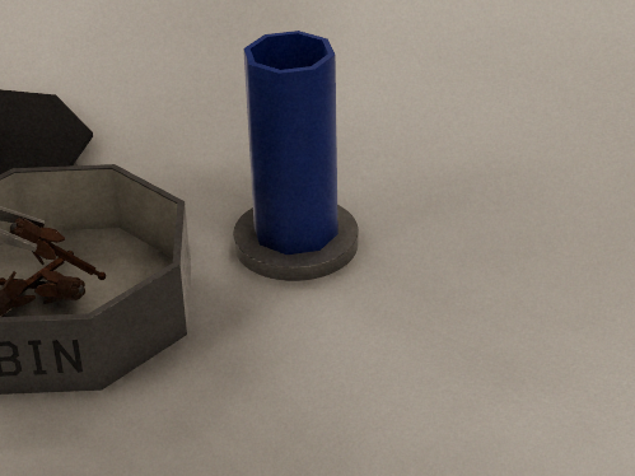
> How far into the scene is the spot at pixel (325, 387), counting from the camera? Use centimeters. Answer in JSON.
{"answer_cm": 68.9}
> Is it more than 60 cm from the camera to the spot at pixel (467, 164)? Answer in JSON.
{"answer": true}
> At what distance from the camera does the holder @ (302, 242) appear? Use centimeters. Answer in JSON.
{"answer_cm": 76.5}
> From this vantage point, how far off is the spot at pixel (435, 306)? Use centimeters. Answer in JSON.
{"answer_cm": 74.3}
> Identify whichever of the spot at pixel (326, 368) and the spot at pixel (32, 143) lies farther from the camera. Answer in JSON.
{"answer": "spot at pixel (32, 143)"}
